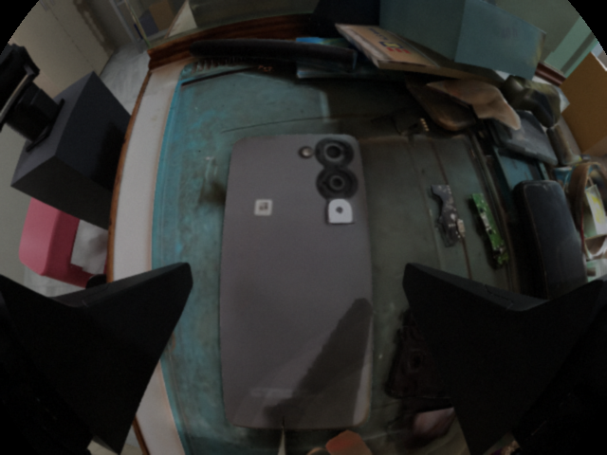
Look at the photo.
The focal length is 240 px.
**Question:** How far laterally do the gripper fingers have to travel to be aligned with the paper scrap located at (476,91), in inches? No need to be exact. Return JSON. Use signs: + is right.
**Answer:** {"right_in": 5}

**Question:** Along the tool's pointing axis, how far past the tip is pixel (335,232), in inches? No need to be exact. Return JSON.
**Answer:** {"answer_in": 1}

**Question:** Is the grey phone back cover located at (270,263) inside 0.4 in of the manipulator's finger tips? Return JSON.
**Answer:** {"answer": false}

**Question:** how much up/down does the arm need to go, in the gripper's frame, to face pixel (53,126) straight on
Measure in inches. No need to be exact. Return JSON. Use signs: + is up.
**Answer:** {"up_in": 5}

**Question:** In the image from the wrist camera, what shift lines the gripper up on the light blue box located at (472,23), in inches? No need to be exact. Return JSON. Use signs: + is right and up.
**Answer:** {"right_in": 4, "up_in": 5}

